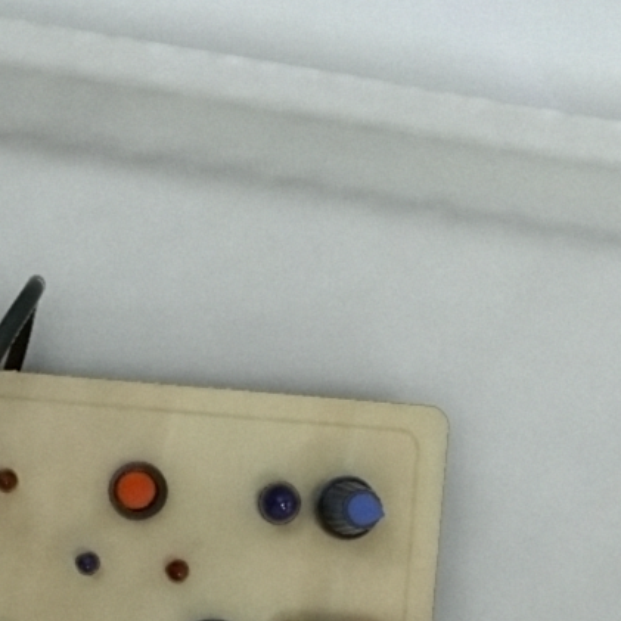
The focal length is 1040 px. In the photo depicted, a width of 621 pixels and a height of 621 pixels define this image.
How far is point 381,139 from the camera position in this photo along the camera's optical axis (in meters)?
0.289

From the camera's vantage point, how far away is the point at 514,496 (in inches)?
11.89

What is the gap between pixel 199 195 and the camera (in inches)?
11.80

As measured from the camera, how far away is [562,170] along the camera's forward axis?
29.6cm

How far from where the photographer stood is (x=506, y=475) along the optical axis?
302 mm

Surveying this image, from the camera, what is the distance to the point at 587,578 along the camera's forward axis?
0.302 m

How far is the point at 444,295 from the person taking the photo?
12.10 inches

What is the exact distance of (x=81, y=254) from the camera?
291mm

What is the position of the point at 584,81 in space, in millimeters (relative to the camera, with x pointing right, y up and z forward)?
(76, 63, 330)

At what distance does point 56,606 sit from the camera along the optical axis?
0.804 feet
